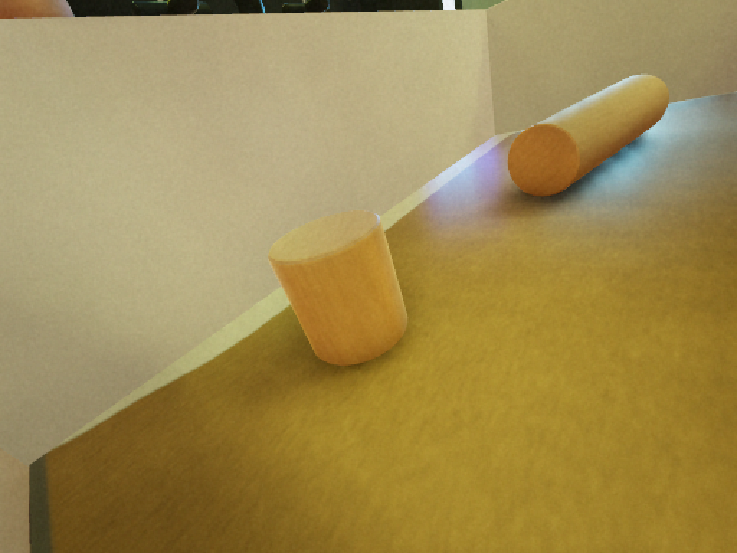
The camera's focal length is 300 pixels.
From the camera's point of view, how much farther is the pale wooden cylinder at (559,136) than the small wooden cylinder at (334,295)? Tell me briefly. Estimated 0.047m.
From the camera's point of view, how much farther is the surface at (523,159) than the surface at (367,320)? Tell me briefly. Estimated 0.057m.
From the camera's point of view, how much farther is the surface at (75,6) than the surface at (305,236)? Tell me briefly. Estimated 0.079m.
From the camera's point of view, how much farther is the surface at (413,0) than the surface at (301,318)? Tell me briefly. Estimated 0.188m.
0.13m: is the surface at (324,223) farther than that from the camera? no
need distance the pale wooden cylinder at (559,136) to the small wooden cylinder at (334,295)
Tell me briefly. Approximately 0.108m.
